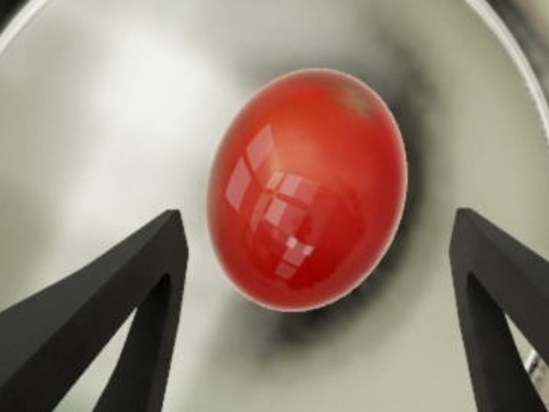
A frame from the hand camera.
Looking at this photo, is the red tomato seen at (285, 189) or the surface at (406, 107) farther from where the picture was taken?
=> The surface at (406, 107)
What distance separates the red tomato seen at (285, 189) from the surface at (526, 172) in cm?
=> 10.2 centimeters
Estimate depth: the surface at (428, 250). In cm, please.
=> 18.3 centimeters
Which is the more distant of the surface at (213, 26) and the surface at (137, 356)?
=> The surface at (213, 26)
